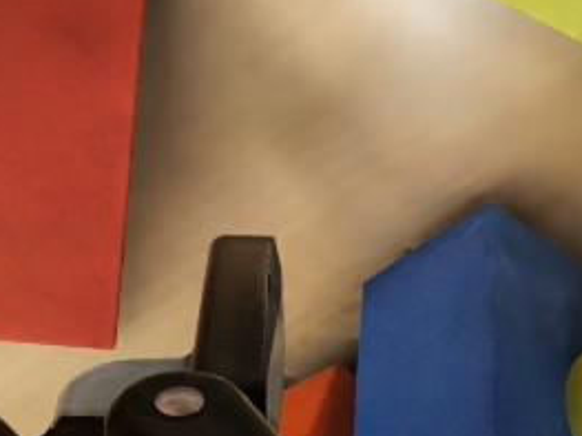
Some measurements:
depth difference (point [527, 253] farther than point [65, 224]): 4.4 cm
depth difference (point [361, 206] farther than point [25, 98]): 5.2 cm
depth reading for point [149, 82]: 25.5 cm
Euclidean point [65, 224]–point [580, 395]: 9.5 cm
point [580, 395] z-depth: 24.9 cm
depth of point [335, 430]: 28.2 cm
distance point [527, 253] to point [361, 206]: 3.4 cm
